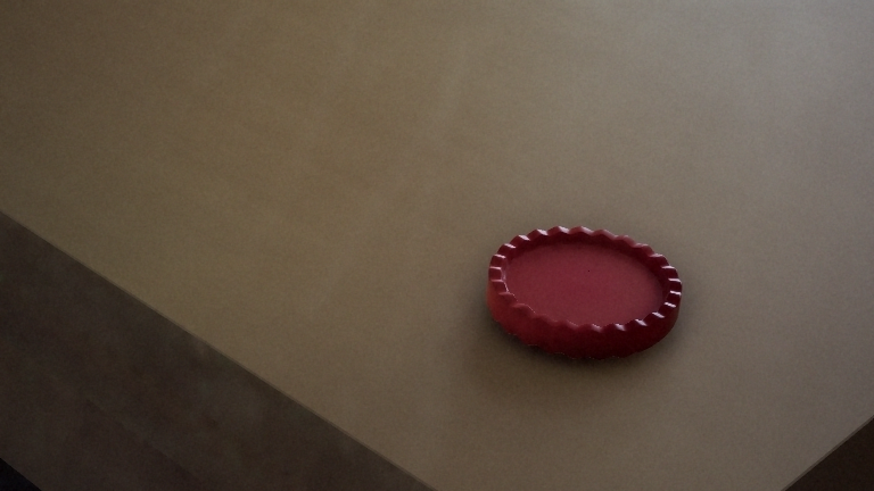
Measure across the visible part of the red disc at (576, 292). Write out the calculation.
Actual size ≈ 3.3 cm
Opposite edges: (487, 279), (679, 307)
Size in pixels = √((679 - 487)² + (307 - 279)²) = 194 px
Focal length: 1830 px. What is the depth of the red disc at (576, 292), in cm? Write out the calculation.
Distance = focal length × actual size / size in pixels = 1830 × 3.3 / 194 = 31.1 cm
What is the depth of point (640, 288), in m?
0.315
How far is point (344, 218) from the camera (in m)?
0.342
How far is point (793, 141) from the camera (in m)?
0.359
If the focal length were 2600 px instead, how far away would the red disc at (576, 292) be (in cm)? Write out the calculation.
Distance = focal length × actual size / size in pixels = 2600 × 3.3 / 194 = 44.2 cm
